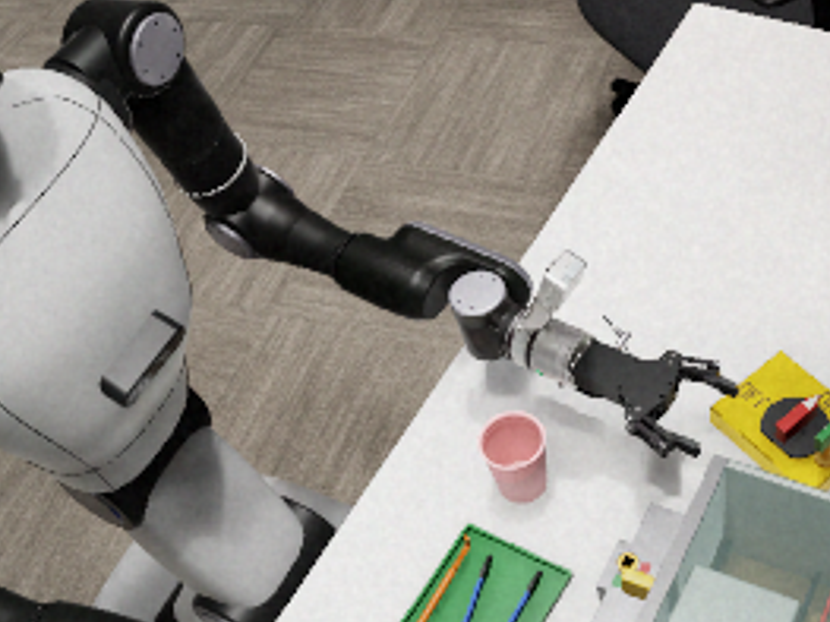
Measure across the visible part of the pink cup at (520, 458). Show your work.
Real size ~ 9.8 cm
Edges: (496, 413), (541, 495)
Apparent size = sqrt((541 - 496)**2 + (495 - 413)**2) = 94 px
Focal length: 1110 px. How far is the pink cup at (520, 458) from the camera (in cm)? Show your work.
Depth = focal length * real size / apparent size = 1110 * 9.8 / 94 = 115.7 cm
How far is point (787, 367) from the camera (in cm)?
112.8
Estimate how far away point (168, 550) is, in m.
1.23
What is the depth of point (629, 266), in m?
1.30
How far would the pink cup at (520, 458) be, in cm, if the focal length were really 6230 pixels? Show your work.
Depth = focal length * real size / apparent size = 6230 * 9.8 / 94 = 649.5 cm
